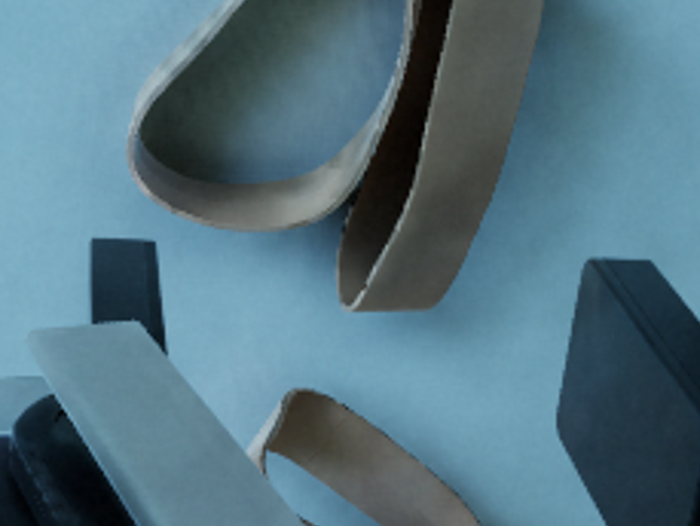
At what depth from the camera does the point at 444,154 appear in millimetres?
222

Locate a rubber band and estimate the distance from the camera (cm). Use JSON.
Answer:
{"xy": [469, 114], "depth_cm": 22.1}

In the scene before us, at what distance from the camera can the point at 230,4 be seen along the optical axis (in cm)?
21.6

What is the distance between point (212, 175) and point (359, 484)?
0.190ft

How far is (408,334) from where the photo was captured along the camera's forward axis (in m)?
0.254

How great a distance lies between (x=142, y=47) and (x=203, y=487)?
13.7cm

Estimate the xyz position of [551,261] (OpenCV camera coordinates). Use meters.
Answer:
(0.031, 0.000, 0.253)

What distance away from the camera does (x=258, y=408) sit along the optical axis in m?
0.256

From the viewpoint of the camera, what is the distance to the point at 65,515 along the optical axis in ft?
0.366

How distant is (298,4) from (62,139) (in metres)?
0.039

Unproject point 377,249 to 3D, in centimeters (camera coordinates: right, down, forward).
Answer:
(0.4, -0.2, 24.5)

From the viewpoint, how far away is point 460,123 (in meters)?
0.221

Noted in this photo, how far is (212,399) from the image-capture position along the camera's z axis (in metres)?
0.254

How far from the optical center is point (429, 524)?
26.7 cm
